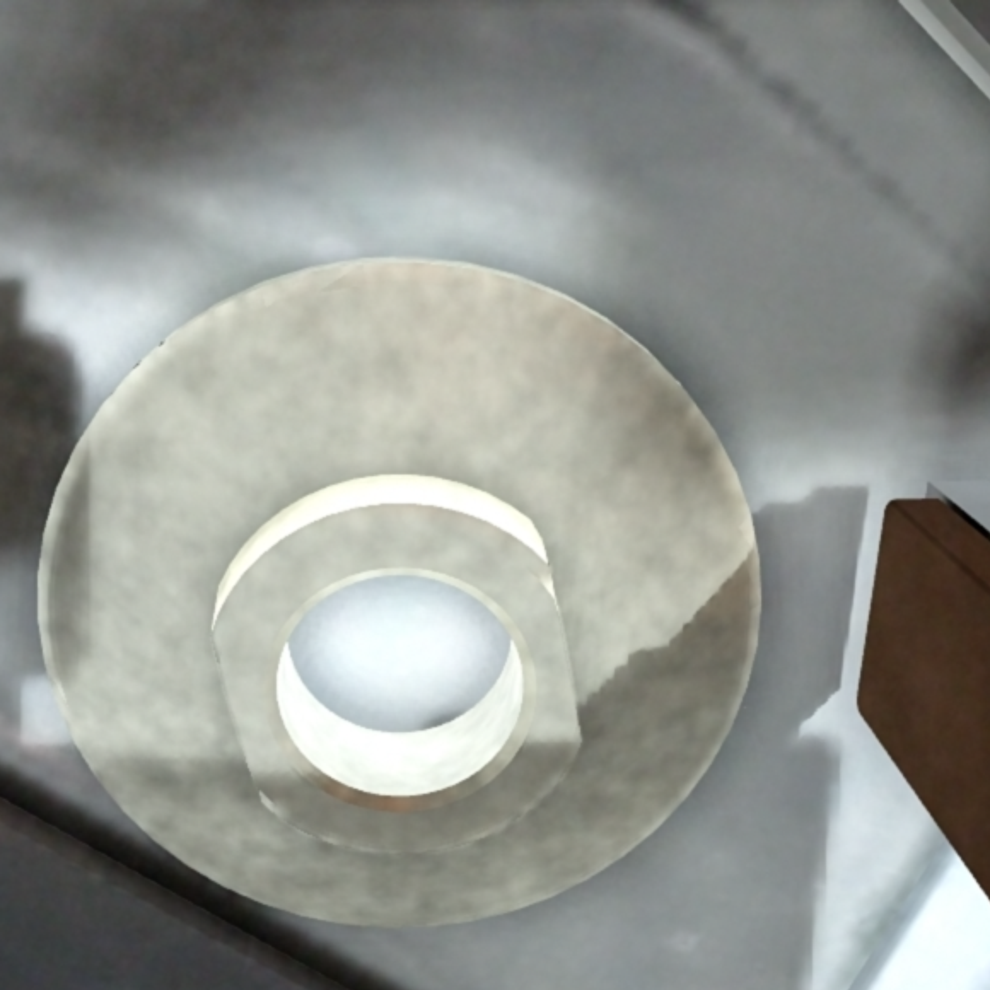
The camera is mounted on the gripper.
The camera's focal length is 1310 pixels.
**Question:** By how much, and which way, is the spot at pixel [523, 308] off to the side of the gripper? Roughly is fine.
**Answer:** Right: 1 centimetre

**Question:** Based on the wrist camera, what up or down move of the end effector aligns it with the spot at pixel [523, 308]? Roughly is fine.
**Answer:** Up: 2 centimetres

